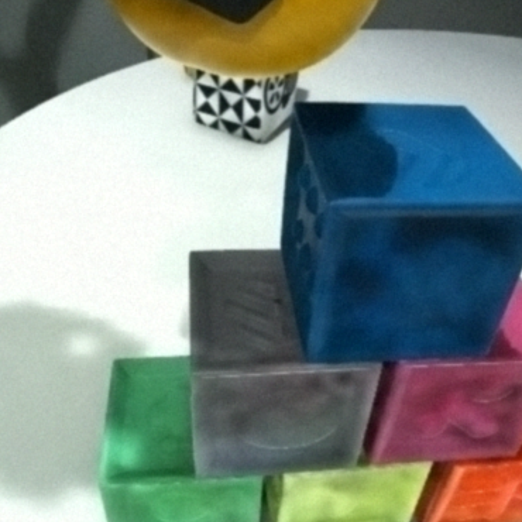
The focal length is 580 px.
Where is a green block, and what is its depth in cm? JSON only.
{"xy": [140, 473], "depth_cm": 19.1}
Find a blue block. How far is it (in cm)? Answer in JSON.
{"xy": [453, 229], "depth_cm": 14.0}
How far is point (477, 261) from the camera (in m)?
0.147
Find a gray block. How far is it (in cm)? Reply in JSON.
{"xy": [249, 395], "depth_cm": 17.0}
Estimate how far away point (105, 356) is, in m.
0.297
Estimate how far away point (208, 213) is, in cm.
40.5
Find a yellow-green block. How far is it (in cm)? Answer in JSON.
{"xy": [385, 507], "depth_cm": 22.3}
